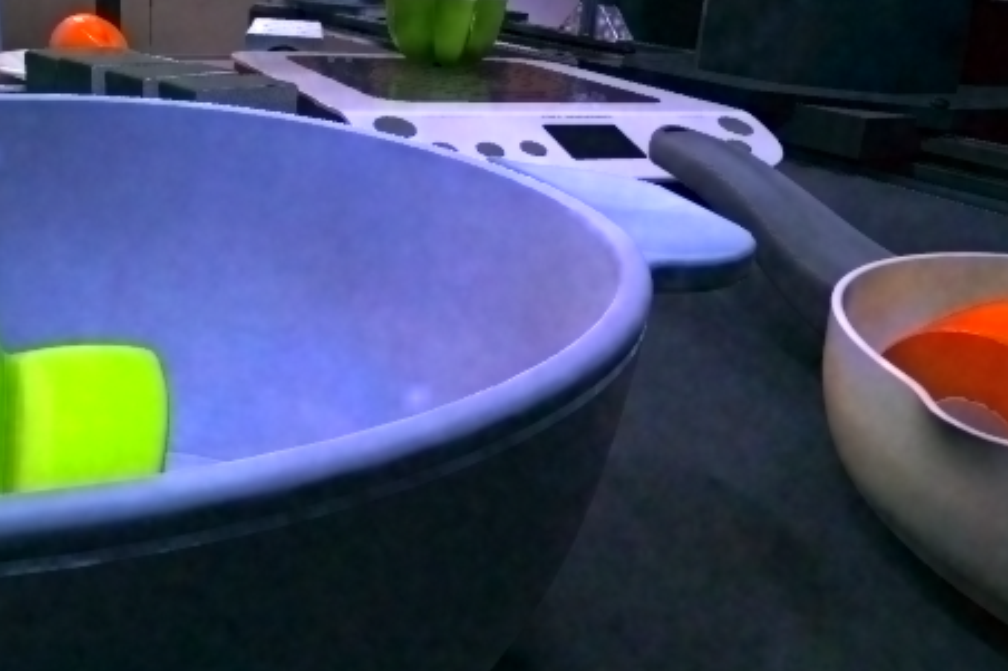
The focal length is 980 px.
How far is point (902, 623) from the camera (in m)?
0.13
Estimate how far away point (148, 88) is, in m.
0.30
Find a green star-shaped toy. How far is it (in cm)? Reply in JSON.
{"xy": [427, 39], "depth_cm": 38.6}
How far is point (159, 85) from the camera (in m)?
0.30
